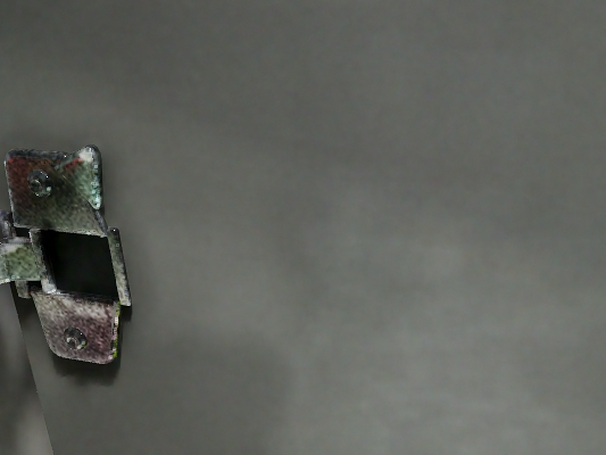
Q1. the depth at the spot at <474, 414> in centimeters? A rough figure will do.
A1. 18 centimetres from the camera.

Q2. What's the range from the camera to the spot at <473, 152> in centimeters? A rough figure will do.
A2. About 15 centimetres.

Q3. How much distance lies between the spot at <168, 108> and the spot at <473, 152>, point to point in centimeters? A rough figure will do.
A3. It's about 7 centimetres.

Q4. What is the distance between the camera and the spot at <187, 41> in centimeters? A rough figure will do.
A4. 16 centimetres.

Q5. Now determine: the spot at <373, 358> or the spot at <599, 92>, which is farther from the camera?
A5. That's the spot at <373, 358>.

Q6. Give the depth of the spot at <168, 108> relative to the camera. (Unit: centimeters) A rough figure will do.
A6. About 17 centimetres from the camera.

Q7. The spot at <68, 14>: more than 8.8 centimetres from the lens or not? Return a boolean.
A7. true

